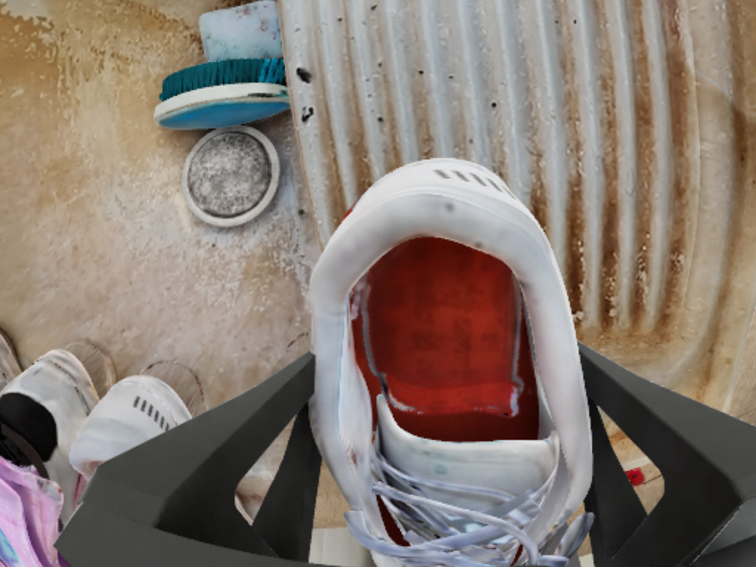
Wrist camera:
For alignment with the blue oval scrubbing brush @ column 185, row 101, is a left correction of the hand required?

Yes.

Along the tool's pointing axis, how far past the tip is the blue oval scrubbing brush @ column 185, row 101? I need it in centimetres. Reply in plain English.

To be level with the blue oval scrubbing brush @ column 185, row 101, the gripper must still advance 21.0 centimetres.

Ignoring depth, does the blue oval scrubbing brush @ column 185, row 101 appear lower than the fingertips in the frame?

No.

